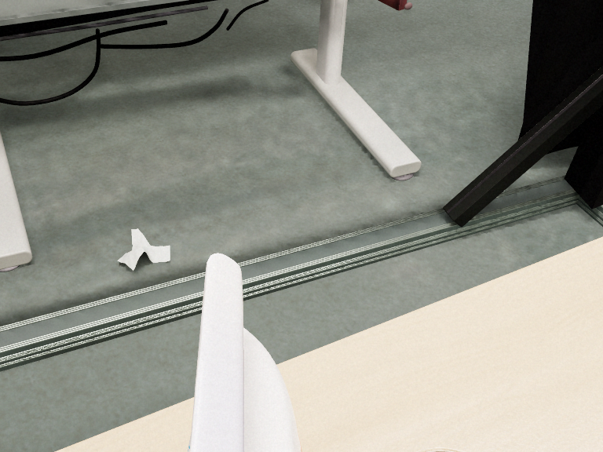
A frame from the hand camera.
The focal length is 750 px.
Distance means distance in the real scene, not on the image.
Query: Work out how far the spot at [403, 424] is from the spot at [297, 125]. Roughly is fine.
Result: approx 1.3 m
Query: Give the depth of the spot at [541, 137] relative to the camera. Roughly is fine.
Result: Looks like 1.3 m.
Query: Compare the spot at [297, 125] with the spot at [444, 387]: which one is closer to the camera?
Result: The spot at [444, 387] is nearer.
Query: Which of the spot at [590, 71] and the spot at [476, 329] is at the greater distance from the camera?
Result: The spot at [590, 71], by depth.
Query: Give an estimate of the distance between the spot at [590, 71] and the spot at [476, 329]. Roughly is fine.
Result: Roughly 1.2 m in a straight line.
